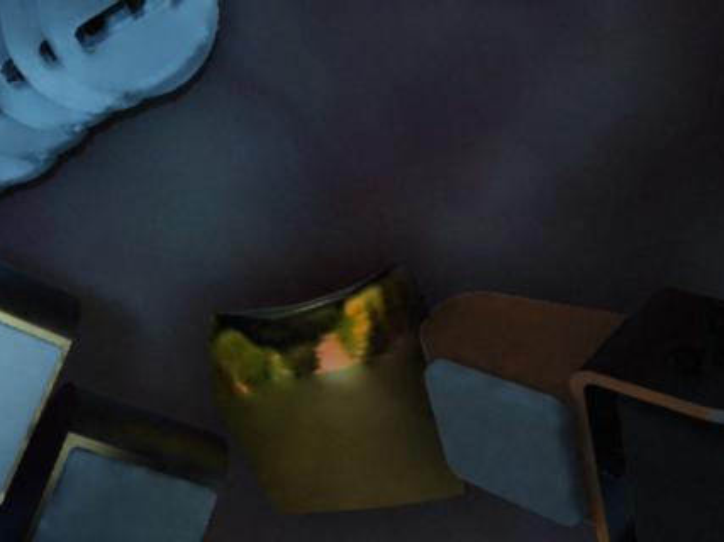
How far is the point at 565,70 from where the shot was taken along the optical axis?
0.156 m

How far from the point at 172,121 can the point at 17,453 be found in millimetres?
64

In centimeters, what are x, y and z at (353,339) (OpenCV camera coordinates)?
(-0.1, 1.1, 14.6)

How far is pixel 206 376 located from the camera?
194 mm

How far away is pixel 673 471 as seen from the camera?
0.388 ft

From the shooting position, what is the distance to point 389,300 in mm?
145

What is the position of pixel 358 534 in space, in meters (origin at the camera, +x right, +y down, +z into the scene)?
(-0.001, 0.059, 0.211)

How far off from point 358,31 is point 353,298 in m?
0.046

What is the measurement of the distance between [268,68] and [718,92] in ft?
0.243

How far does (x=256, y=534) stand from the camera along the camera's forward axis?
0.703ft

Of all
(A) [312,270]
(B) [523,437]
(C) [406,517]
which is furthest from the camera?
(C) [406,517]

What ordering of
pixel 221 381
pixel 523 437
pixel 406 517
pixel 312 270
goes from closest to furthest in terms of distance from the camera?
pixel 523 437 < pixel 221 381 < pixel 312 270 < pixel 406 517

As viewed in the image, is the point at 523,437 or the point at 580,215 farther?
the point at 580,215

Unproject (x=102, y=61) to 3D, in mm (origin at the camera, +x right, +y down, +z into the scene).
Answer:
(-43, -35, 156)

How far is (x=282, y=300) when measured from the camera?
0.601 feet

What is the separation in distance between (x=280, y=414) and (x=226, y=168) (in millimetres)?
46

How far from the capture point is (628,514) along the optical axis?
0.139 m

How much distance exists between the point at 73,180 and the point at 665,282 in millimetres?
110

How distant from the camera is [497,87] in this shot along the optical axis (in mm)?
159

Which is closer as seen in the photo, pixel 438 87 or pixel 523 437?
pixel 523 437

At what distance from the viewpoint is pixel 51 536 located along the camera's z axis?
0.464ft

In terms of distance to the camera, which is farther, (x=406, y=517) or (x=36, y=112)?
(x=406, y=517)

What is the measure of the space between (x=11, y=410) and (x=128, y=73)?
0.194 ft
